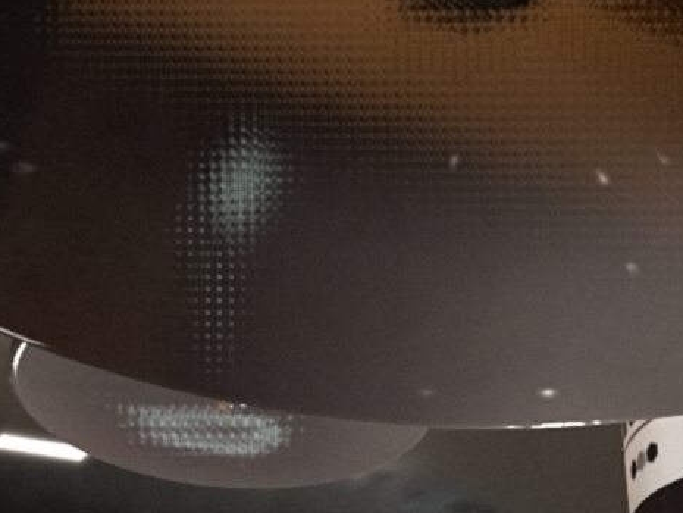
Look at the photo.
### Which is at less depth: the point at x=507, y=262 or the point at x=18, y=371? Tell me briefly.
The point at x=507, y=262, it seems.

### Judge whether the point at x=50, y=343 lies more than 20 cm away from the camera.
No

### In this photo, does the point at x=34, y=243 lie less than 4.4 cm from the point the shot was taken from?
No

### How far does the point at x=213, y=133 lie from the point of view of this shot? Give it in centimetres. Answer in a sentence.
It's about 8.4 cm away.

### The point at x=118, y=328 nearer to the lens than the point at x=623, y=113?
No

### Length of the straight line joining the point at x=507, y=262 and the point at x=18, y=371? Give it in centimetres. Tell me briefly.
About 17.9 cm.

